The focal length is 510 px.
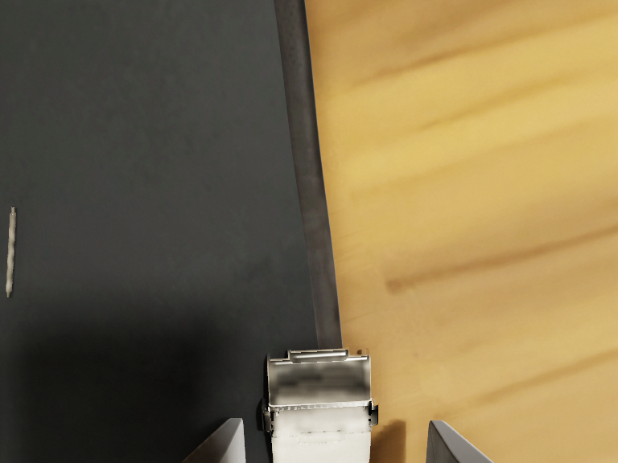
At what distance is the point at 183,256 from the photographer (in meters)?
0.104

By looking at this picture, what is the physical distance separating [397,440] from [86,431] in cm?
7.2

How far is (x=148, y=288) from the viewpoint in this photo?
0.106 metres

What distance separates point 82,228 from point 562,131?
0.096 m

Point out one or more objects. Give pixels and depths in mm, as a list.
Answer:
- loose silver pin (11,251): 101 mm
- small silver watch component (308,421): 110 mm

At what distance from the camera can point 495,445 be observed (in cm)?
12.5

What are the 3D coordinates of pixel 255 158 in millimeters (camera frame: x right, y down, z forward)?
(-10, -14, 98)

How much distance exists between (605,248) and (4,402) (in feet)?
0.442

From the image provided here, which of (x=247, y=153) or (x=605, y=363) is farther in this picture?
(x=605, y=363)

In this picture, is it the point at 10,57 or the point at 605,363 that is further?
the point at 605,363

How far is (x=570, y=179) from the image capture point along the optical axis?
0.104 metres

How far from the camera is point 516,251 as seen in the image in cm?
10.8

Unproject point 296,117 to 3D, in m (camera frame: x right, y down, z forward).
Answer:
(-0.002, -0.021, 0.095)

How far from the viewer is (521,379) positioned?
0.390ft

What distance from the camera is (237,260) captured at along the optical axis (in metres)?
0.104

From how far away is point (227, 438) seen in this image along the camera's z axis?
9.5 cm

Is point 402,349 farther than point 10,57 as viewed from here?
Yes

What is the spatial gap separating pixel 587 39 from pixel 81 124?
94mm
